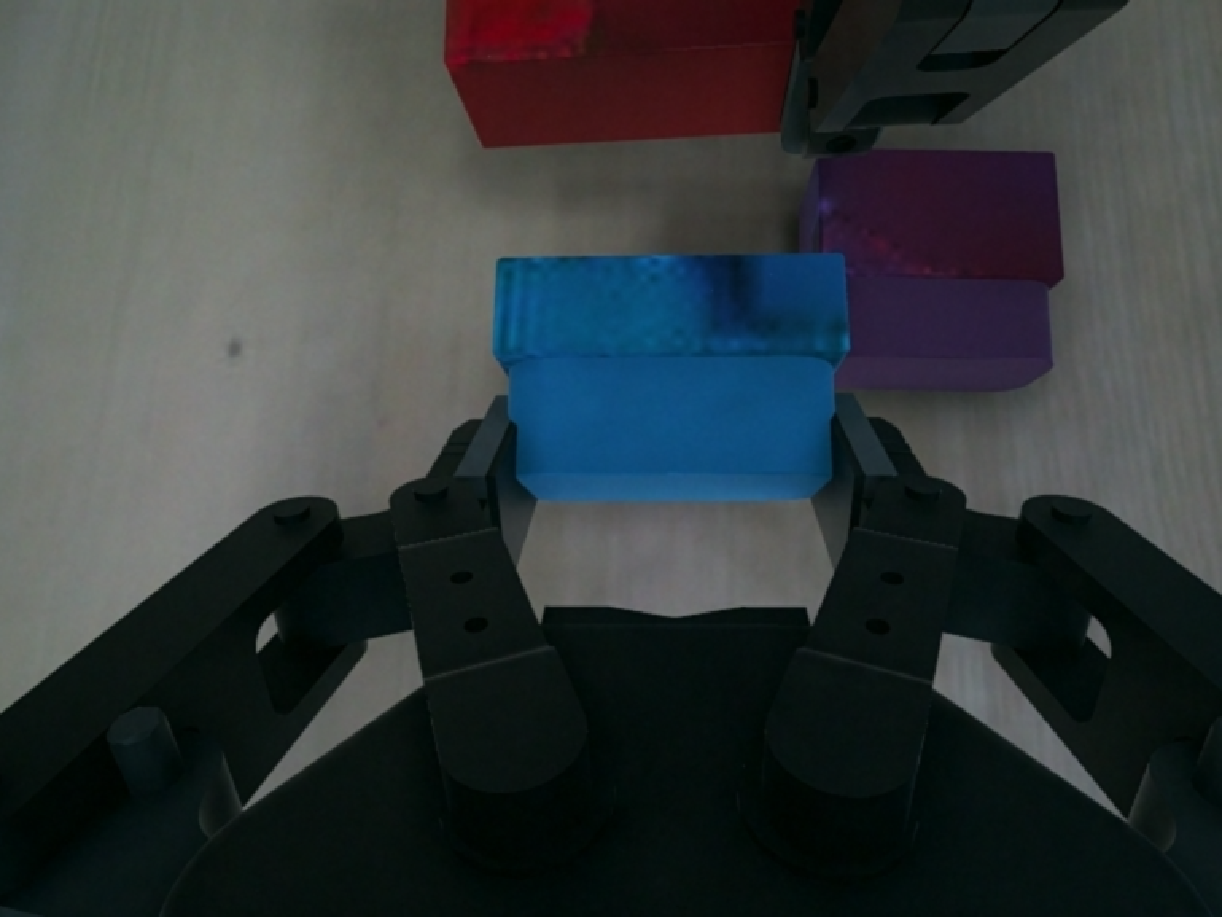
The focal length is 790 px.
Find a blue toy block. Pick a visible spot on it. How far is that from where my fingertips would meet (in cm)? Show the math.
Where the fingertips would meet: pixel (673, 444), depth: about 15.7 cm
Blue toy block: pixel (700, 389), depth: about 13.8 cm
Forward = object depth - fingertip depth = 13.8 - 15.7 = -1.9 cm
Right of the fingertips: about 0.4 cm
Down from the fingertips: about -0.9 cm
Distance = sqrt(forward^2 + right^2 + down^2) = sqrt((-1.9)^2 + 0.4^2 + (-0.9)^2) = 2.1 cm
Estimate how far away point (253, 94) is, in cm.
25.3
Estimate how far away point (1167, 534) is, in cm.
21.8
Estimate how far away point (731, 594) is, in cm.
21.8
